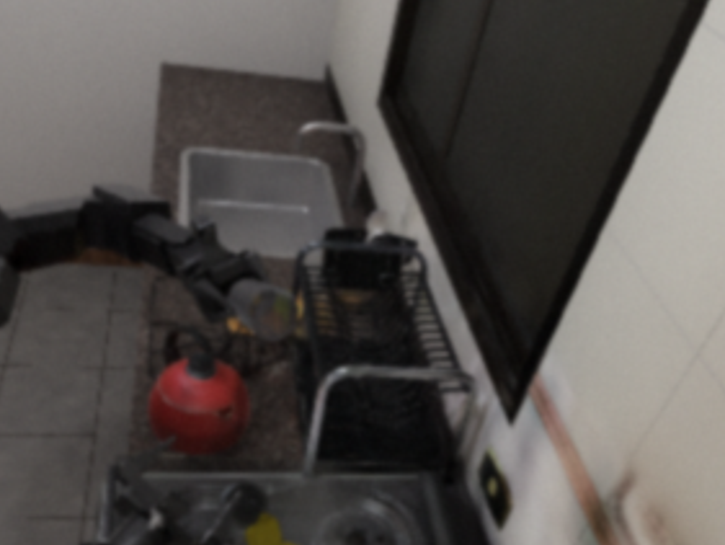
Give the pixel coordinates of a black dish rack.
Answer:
(383, 262)

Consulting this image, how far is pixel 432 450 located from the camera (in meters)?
1.427

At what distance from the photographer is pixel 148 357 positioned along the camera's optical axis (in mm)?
1546

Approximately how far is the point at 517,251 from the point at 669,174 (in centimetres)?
46.5

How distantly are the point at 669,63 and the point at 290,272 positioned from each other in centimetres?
114.5

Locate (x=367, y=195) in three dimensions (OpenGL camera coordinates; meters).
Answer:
(0.014, 0.203, -2.176)

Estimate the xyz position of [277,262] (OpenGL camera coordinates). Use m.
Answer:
(-0.212, 0.016, -1.910)

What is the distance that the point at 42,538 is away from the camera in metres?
2.097

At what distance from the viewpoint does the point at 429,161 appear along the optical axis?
5.898 feet

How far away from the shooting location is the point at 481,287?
1.443 meters

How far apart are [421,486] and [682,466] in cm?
56.7

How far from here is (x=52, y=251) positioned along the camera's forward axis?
1.192 metres

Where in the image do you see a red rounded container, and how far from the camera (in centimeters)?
(197, 427), 130.9 centimeters

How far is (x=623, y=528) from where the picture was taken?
88.2 centimetres

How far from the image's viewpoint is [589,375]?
98.8cm
